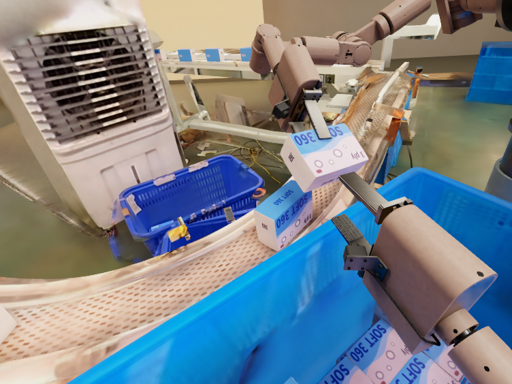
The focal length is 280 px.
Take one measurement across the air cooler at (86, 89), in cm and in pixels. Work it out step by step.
True span ≈ 82.7 cm
Endpoints: (19, 129), (153, 50)
Span in pixels = √((153 - 19)² + (129 - 50)²) = 156 px
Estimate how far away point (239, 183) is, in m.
1.853
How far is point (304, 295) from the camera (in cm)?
51.1
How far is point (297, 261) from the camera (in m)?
0.465
